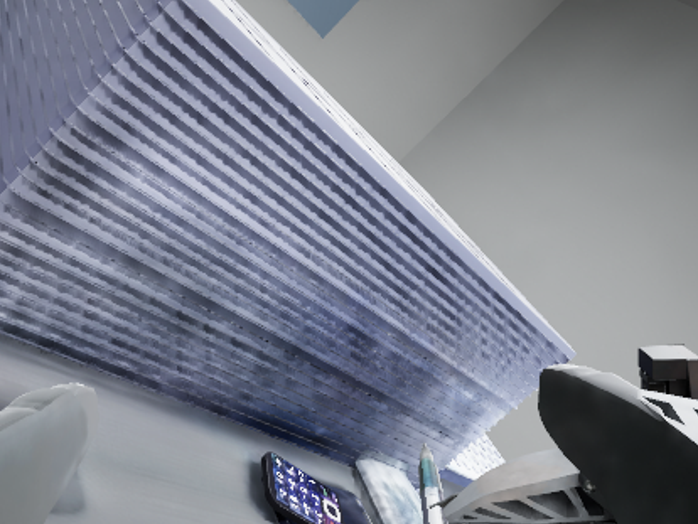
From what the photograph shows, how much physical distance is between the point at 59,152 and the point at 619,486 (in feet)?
1.006

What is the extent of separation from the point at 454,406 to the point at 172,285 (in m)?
0.324

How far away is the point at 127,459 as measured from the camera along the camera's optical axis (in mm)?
384

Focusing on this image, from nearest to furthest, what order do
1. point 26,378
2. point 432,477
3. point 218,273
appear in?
point 432,477, point 26,378, point 218,273

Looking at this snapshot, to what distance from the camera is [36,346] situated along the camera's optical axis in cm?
39.2

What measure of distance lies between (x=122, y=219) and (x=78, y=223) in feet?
0.075

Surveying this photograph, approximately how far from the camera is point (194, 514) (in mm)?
395

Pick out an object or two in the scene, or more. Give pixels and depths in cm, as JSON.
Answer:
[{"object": "dark blue keypad phone", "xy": [304, 499], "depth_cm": 47.2}]

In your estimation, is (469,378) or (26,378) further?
(469,378)

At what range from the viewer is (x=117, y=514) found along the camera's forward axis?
346 millimetres

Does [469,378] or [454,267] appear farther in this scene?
[469,378]

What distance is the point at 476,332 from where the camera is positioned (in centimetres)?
57.2

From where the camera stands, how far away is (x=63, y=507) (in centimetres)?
32.1

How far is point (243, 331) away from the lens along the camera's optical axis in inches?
18.03

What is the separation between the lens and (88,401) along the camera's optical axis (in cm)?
11.7

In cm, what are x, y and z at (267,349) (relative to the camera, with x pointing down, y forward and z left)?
(6.2, 47.8, 5.8)

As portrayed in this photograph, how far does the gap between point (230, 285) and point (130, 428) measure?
0.348ft

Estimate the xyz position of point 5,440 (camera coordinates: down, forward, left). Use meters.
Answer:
(0.024, 0.090, 0.047)
